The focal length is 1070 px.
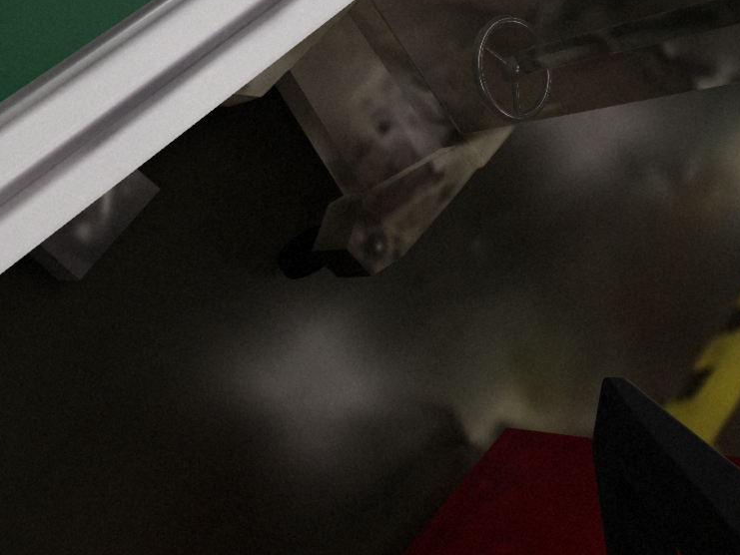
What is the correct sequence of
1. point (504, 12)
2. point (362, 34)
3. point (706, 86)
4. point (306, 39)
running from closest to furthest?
1. point (706, 86)
2. point (504, 12)
3. point (306, 39)
4. point (362, 34)

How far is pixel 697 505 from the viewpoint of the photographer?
11.7cm

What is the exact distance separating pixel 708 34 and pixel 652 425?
965mm

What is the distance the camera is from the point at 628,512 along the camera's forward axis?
14.7 centimetres

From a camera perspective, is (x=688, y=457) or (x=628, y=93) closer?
(x=688, y=457)

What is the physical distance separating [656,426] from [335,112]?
1.188 metres

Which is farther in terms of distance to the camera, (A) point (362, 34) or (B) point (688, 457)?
(A) point (362, 34)

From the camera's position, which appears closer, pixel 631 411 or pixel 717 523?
pixel 717 523

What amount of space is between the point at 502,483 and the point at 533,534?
13.0 cm

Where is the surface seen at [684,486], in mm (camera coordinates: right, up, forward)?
(35, -23, 121)

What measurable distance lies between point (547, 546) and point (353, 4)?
699mm

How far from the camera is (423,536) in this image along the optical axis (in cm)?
146.2

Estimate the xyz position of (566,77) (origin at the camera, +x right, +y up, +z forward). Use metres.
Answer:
(0.215, 0.219, 1.174)

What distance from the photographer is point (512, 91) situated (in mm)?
1030

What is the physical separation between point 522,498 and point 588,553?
0.537ft

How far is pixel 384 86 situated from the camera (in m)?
1.349

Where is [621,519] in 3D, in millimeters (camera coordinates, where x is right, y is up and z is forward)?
(34, -33, 146)

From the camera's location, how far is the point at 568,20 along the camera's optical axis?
111.3 centimetres

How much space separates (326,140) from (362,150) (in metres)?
0.048

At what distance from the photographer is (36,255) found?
119.1cm

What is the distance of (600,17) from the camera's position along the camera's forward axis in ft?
3.558

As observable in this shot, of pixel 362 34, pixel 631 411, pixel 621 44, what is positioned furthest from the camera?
pixel 362 34

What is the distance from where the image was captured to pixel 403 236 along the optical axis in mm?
1326
